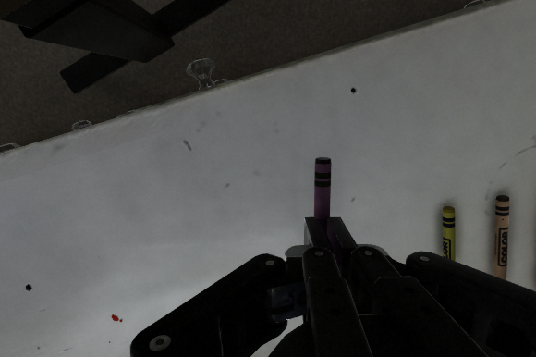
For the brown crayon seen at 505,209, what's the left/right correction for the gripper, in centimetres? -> 13.8 cm to the right
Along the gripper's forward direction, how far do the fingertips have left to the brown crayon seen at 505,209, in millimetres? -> about 58 mm
